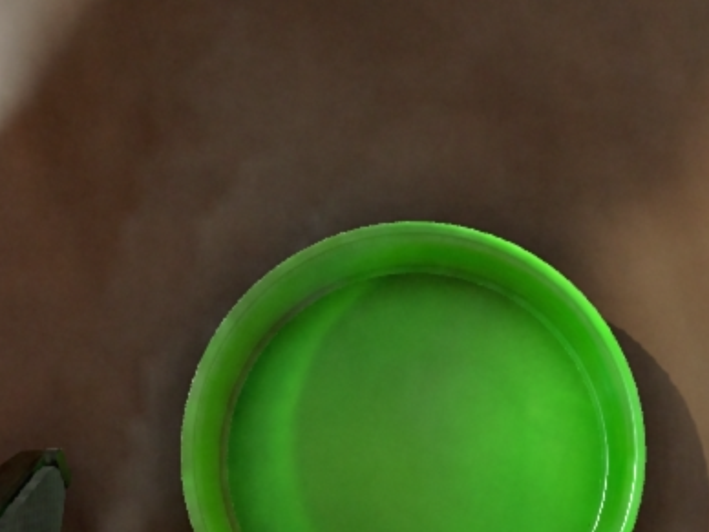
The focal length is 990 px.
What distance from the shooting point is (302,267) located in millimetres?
130

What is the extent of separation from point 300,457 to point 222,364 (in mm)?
17

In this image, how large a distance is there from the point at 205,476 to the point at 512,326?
0.151 ft

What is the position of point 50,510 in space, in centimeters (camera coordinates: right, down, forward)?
(-3.5, 2.8, 11.4)

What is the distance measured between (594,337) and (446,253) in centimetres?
2.3

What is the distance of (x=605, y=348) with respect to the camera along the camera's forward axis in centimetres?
12.3

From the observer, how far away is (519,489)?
0.129 metres

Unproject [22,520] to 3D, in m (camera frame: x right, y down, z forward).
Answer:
(-0.035, 0.027, 0.107)

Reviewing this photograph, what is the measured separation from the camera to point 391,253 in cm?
13.5

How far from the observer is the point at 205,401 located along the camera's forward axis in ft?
0.416

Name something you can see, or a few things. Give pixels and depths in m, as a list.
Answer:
- green cap (408, 437): 0.132 m

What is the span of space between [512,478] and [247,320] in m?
0.041

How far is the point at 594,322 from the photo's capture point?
124 millimetres

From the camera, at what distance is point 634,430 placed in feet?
0.391

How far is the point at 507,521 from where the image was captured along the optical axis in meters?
0.128
